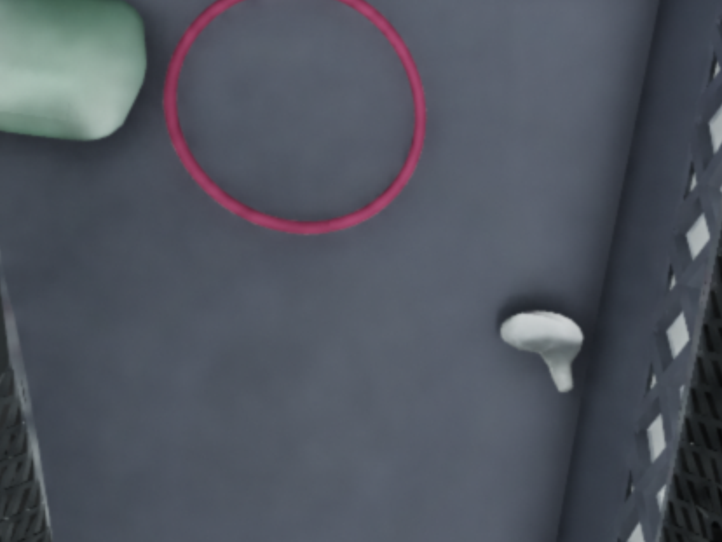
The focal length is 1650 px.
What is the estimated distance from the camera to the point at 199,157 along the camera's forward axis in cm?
27.8

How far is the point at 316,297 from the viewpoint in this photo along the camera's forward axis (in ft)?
0.926

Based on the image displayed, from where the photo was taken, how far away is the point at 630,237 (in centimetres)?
27.8

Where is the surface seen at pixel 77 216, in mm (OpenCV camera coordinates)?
(-48, -9, 278)

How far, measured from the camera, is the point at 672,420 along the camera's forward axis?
0.255 metres

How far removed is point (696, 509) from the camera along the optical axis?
113 mm

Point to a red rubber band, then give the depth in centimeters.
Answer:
(307, 225), 27.8 centimeters

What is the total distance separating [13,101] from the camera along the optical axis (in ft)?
0.873

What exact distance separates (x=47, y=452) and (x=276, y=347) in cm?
4.3

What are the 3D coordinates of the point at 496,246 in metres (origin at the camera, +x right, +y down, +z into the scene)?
(0.023, -0.004, 0.284)

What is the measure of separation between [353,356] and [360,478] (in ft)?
0.071

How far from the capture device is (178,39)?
0.906 ft

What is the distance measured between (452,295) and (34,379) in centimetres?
7.3

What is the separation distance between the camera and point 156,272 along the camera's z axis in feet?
0.918

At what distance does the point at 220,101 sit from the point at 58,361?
0.170 feet
